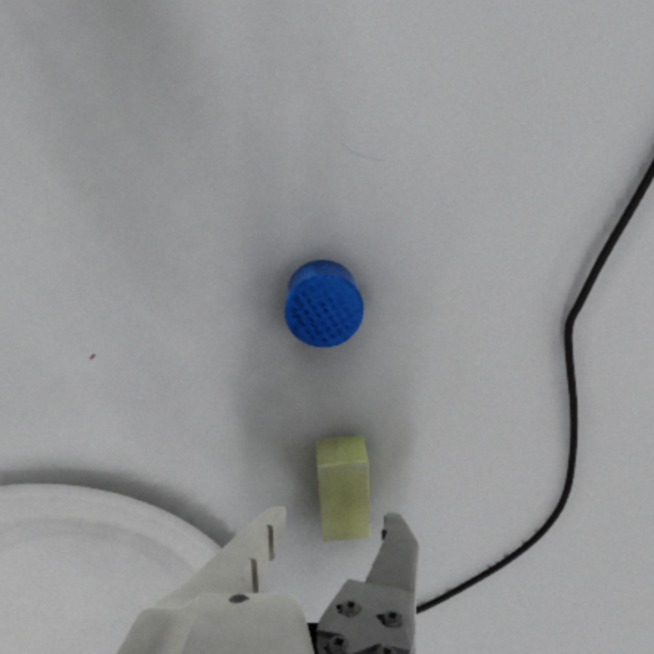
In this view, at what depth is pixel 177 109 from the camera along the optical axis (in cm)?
15.2

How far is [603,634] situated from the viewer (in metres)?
0.258

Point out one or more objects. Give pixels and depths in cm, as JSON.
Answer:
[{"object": "pale yellow block", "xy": [346, 465], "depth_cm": 18.3}, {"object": "blue cylinder", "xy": [316, 297], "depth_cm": 15.4}]

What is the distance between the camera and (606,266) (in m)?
0.177

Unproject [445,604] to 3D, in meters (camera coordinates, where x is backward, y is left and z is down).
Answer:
(-0.242, -0.063, 0.147)

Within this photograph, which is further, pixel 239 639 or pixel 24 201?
pixel 24 201

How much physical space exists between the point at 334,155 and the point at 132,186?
6.8 cm

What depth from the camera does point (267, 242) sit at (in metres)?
0.169

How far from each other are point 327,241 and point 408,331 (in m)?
0.048

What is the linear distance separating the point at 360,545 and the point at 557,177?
18.2 cm

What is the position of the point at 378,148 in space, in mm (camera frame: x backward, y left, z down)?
(-158, -18, -60)

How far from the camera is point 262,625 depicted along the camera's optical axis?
0.323 ft

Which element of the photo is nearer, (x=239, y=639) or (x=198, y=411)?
(x=239, y=639)

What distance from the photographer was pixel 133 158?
0.515ft

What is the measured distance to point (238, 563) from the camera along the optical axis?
13.9cm

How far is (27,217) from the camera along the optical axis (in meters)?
0.162

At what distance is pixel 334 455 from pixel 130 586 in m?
0.124

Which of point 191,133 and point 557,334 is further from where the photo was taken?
point 557,334
